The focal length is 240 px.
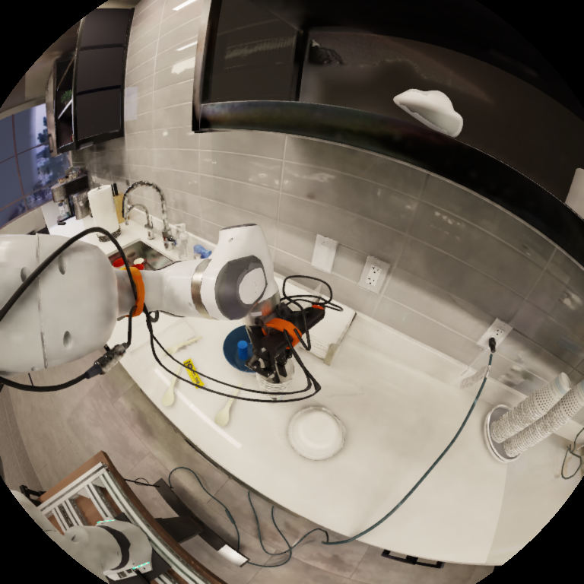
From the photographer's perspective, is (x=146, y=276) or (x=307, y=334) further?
(x=307, y=334)

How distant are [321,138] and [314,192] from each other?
405 millimetres

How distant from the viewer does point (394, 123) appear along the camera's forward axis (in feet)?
0.650

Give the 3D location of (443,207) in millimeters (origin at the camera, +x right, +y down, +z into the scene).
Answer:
(368, -204, 471)

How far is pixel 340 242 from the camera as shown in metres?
0.683

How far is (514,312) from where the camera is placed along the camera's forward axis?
1.516 ft

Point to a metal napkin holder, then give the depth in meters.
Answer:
(334, 348), 0.660 meters

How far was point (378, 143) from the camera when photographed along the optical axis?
22.0cm

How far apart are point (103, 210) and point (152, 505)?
170.9 centimetres

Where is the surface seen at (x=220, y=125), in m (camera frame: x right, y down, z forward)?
(-0.116, -0.271, 0.310)

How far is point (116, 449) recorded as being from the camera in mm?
961

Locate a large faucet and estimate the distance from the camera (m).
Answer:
[125,200], 0.873 m

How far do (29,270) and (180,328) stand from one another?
0.717 m

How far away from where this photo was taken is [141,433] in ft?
3.585

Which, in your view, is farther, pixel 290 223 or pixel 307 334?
pixel 290 223

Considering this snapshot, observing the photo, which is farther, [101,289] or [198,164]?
[198,164]

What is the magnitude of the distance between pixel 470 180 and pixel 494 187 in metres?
0.030

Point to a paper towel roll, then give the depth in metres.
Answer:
(100, 211), 1.012 metres

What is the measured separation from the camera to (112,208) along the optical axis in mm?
1082

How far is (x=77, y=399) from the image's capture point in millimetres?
1104
